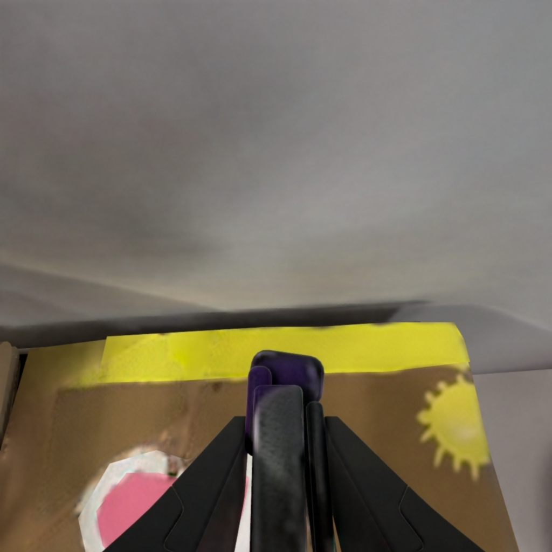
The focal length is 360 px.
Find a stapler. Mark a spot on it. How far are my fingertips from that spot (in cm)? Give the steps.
Where the fingertips would meet: pixel (279, 431), depth ≈ 10.9 cm
Stapler: pixel (287, 455), depth ≈ 9.1 cm
Ahead = object depth - fingertip depth = 9.1 - 10.9 = -1.8 cm
Right of the fingertips ≈ 0.2 cm
Down from the fingertips ≈ -0.2 cm
Total distance = √(ahead² + right² + down²) = √((-1.8)² + 0.2² + (-0.2)²) = 1.8 cm
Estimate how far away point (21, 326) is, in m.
0.213
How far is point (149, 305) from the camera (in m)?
0.195
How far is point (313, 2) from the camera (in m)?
0.062
